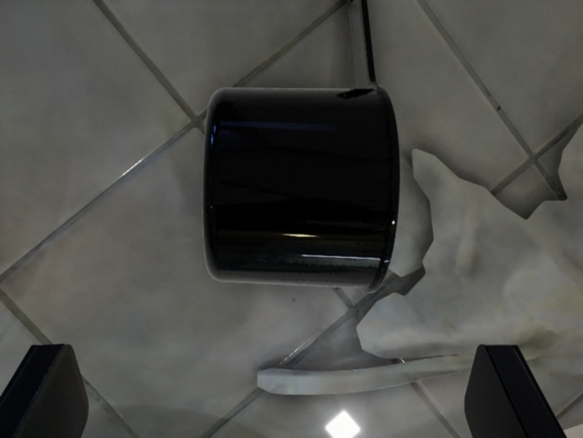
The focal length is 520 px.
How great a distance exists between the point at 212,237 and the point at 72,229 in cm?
9.1

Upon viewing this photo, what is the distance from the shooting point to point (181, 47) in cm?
22.2

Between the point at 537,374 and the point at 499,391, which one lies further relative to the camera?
the point at 537,374

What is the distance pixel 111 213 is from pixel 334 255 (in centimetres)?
10.8

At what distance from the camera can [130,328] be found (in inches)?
9.03

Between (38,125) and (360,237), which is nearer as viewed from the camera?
(360,237)

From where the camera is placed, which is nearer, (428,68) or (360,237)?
(360,237)

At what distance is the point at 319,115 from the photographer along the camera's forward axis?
167mm

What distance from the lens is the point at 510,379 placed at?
9.7cm

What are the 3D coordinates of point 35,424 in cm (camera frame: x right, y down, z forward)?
(-4.5, 3.6, 9.2)

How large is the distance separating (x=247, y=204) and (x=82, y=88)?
0.107 m

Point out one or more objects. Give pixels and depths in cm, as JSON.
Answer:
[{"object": "small black pot", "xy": [265, 210], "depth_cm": 16.0}]

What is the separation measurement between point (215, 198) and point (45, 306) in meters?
0.114

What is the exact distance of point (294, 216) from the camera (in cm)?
16.1

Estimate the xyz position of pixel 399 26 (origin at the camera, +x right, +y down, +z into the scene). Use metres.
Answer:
(0.049, -0.086, 0.234)

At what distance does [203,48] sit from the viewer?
0.733 feet

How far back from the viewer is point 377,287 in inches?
7.11

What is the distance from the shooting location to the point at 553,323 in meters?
0.239
